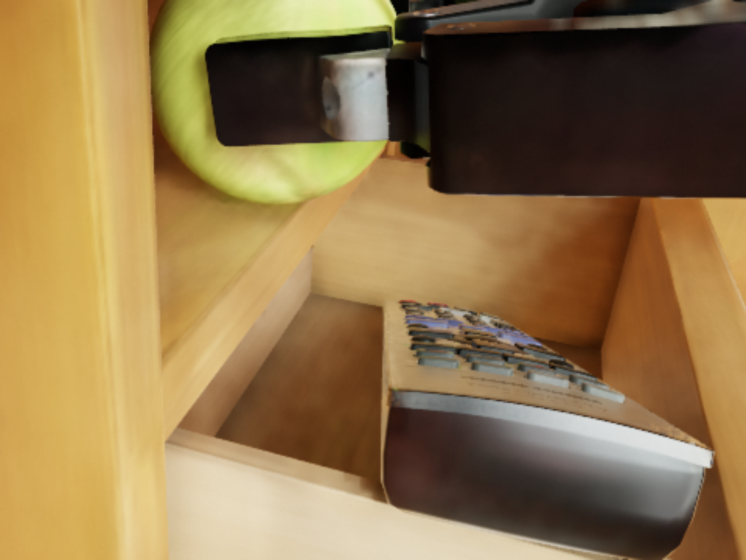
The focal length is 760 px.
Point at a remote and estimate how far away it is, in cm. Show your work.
Position in the image: (474, 458)
Opposite edges: (382, 398), (705, 474)
Span in the image = √((705 - 382)² + (474 - 398)²) = 332 px
True span ≈ 5.0 cm
Depth = focal length × true span / span in the image = 760 × 5.0 / 332 = 11.4 cm
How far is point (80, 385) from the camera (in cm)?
11.2
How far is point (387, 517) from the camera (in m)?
0.130
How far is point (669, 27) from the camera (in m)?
0.108
